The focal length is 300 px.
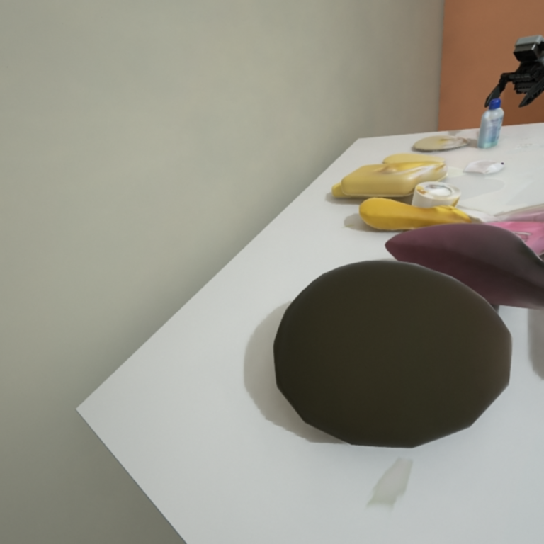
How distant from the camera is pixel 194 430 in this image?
1.290ft

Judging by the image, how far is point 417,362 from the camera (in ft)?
0.815

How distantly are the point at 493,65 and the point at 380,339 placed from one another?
227.2 centimetres

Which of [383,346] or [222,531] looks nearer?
[383,346]

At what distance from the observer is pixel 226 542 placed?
29.3cm

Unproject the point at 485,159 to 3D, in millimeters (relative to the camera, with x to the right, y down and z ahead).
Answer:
(513, -271, 715)

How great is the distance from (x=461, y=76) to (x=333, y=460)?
235.2 centimetres

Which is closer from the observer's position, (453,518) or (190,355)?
(453,518)

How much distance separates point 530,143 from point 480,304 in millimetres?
684

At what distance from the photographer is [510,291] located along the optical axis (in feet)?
1.113

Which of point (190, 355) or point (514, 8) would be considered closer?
point (190, 355)

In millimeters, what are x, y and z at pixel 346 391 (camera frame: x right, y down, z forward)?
(65, 104, 258)

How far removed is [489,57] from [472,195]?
69.22 inches

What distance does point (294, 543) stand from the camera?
0.279 meters

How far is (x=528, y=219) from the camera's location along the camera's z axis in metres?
0.504

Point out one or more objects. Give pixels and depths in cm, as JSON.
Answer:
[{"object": "crumpled white wrapper", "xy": [493, 165], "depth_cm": 66.2}, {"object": "dark brown ovoid", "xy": [430, 327], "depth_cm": 26.1}, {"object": "light blue bottle", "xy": [488, 136], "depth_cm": 73.3}]

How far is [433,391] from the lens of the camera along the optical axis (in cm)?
24.2

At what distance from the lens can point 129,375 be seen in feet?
1.643
